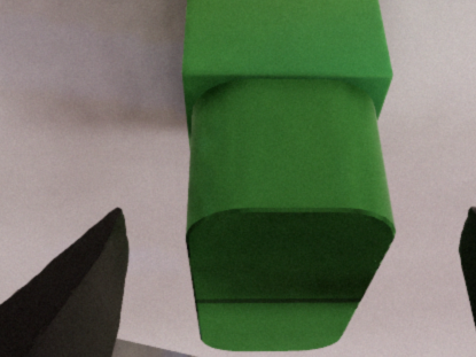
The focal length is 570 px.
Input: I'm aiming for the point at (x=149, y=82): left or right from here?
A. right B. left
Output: B. left
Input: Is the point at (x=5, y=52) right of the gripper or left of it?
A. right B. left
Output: B. left
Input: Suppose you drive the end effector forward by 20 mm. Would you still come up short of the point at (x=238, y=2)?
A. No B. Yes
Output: A. No
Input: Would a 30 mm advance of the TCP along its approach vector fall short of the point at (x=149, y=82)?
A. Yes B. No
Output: A. Yes
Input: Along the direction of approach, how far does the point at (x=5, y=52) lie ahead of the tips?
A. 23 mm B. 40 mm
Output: B. 40 mm
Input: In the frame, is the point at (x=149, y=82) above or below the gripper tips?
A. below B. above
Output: B. above
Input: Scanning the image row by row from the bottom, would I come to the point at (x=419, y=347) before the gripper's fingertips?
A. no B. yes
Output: B. yes
